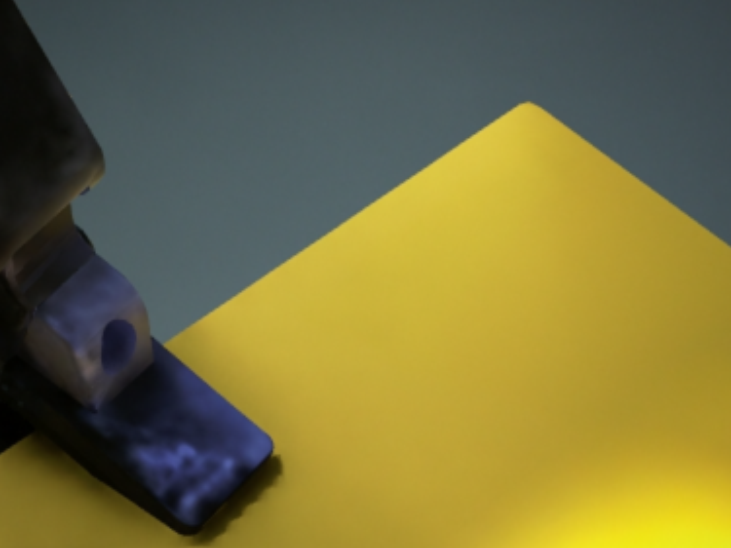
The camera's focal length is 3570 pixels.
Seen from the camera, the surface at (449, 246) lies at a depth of 569 mm.
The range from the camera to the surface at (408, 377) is 548 mm.
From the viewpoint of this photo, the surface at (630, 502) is 539 mm away.
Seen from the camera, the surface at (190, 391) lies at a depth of 533 mm.
